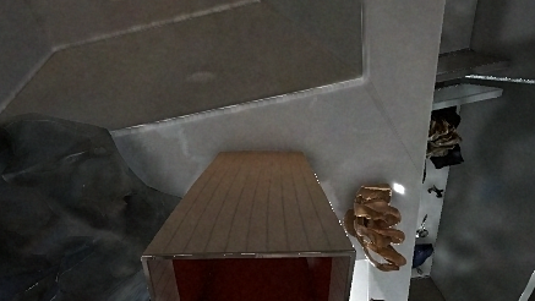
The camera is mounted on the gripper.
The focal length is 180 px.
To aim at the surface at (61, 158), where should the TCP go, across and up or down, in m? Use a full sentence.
Lining the jaws up with the surface at (61, 158) requires a translation of 0.122 m to the left and 0.049 m up.
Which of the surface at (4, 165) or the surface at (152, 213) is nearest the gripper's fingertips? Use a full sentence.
Between the surface at (4, 165) and the surface at (152, 213), the end effector is closest to the surface at (152, 213).
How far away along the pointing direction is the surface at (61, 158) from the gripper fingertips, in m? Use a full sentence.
Ignoring sideways offset, the surface at (61, 158) is ahead of the fingertips along the gripper's pointing direction by 0.035 m.
